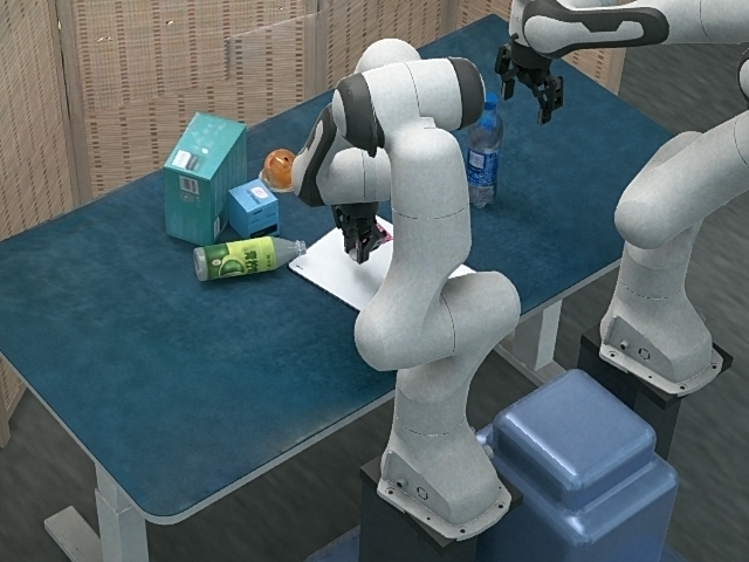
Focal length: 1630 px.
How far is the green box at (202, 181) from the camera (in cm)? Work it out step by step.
Real size ≈ 23.7 cm
Edge pixels: (184, 239), (223, 118)
Size in pixels = √((223 − 184)² + (239 − 118)²) = 127 px
Depth = focal length × real size / size in pixels = 1630 × 23.7 / 127 = 304.2 cm
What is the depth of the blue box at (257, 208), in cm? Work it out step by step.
Real size ≈ 9.5 cm
Edge pixels: (229, 210), (278, 208)
Size in pixels = √((278 − 229)² + (210 − 208)²) = 49 px
Depth = focal length × real size / size in pixels = 1630 × 9.5 / 49 = 316.0 cm
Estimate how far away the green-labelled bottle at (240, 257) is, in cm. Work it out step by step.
Real size ≈ 20.3 cm
Edge pixels: (194, 265), (305, 247)
Size in pixels = √((305 − 194)² + (265 − 247)²) = 112 px
Depth = focal length × real size / size in pixels = 1630 × 20.3 / 112 = 295.4 cm
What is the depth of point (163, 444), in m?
2.656
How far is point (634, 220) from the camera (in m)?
2.542
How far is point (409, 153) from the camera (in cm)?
222.8
